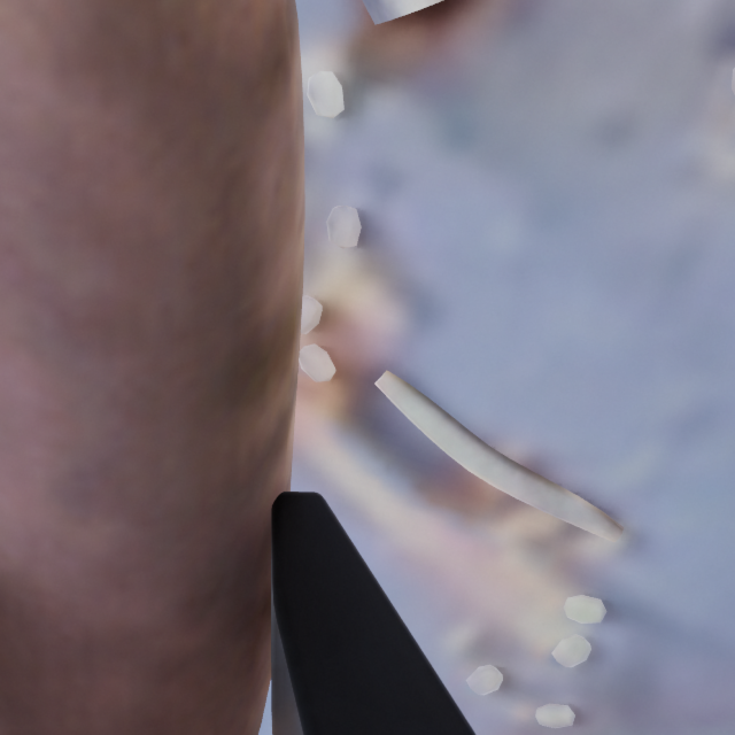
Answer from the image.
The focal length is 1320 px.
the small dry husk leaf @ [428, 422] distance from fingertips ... 7 in
